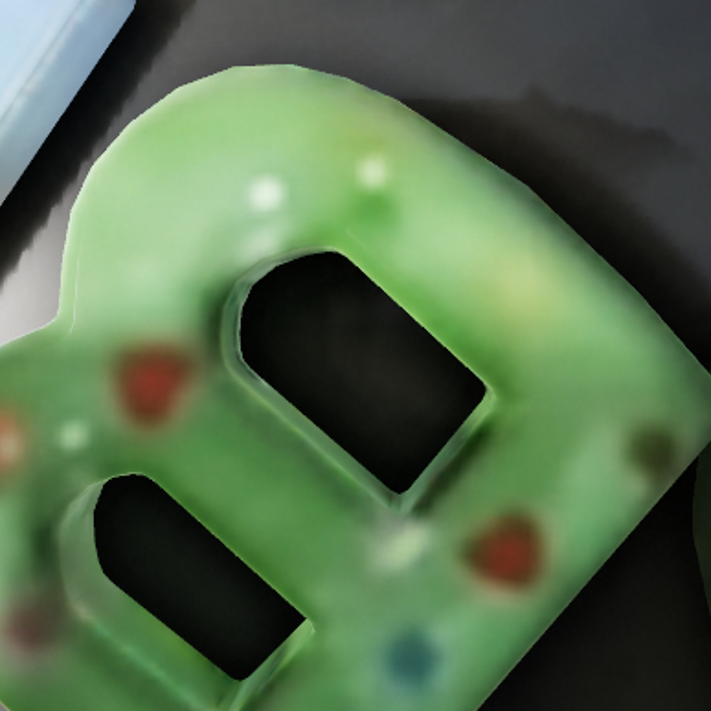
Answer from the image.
### Which is closer: the surface at (160, 212), the surface at (234, 618)?
The nearer one is the surface at (160, 212).

### Can you tell how far the surface at (430, 474) is from the camera, in centimeters? Round it.
Close to 7 centimetres.

### Say how far the surface at (234, 618) is from the surface at (504, 237). Give it in centimeters. Round it.
4 centimetres

